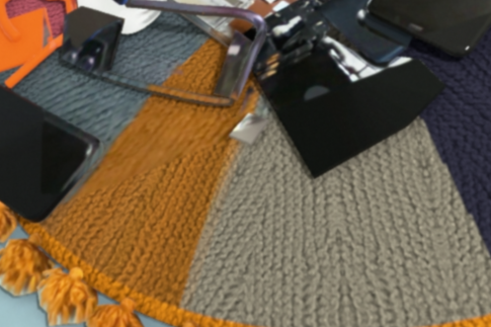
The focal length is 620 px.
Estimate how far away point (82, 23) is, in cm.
49.2
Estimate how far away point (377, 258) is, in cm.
34.0
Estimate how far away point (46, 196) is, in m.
0.422
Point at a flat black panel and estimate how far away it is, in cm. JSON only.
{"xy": [330, 100], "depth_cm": 39.6}
